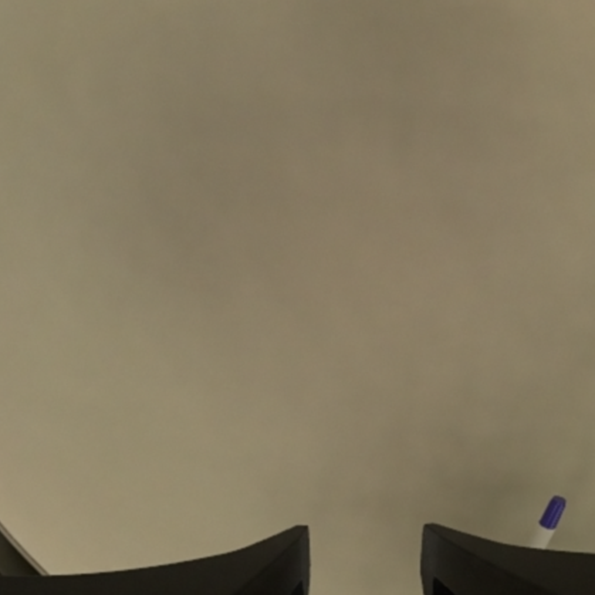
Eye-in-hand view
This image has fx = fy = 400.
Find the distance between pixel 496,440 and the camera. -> around 18.6 centimetres
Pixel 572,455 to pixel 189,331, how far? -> around 22.7 centimetres
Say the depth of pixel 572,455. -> around 18.0 centimetres
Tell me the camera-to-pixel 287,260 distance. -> around 19.3 centimetres
